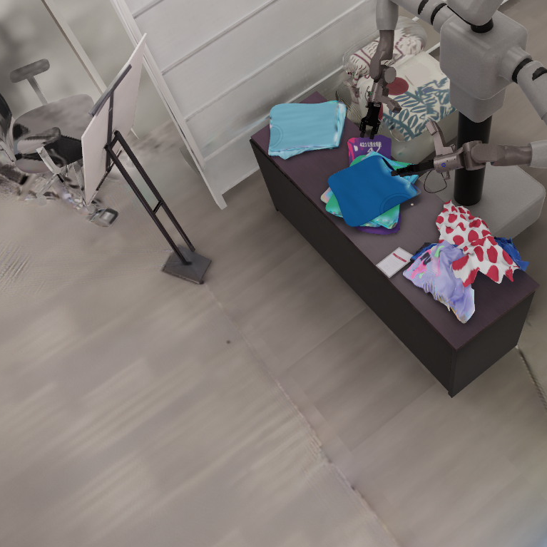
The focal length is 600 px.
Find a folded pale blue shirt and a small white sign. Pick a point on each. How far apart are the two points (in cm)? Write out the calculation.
Folded pale blue shirt: at (318, 123), depth ≈ 279.4 cm
Small white sign: at (401, 256), depth ≈ 238.3 cm
Gap in the image plane ≈ 70.2 cm
Depth gap = 279.4 − 238.3 = 41.1 cm
Total distance = √(gap in the image plane² + depth gap²) = √(70.2² + 41.1²) = 81.3 cm
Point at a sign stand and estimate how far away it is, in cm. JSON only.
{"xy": [105, 135], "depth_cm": 241.4}
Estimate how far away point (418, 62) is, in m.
3.111
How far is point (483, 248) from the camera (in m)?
2.216
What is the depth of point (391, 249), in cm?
241.2
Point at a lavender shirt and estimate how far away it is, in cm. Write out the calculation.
Location: (435, 265)
Opposite edges: (421, 253), (474, 296)
Size in the image = √((474 − 421)² + (296 − 253)²) = 68 px
Physical size ≈ 27.0 cm
Depth = focal length × physical size ÷ size in the image = 600 × 27.0 ÷ 68 = 238.2 cm
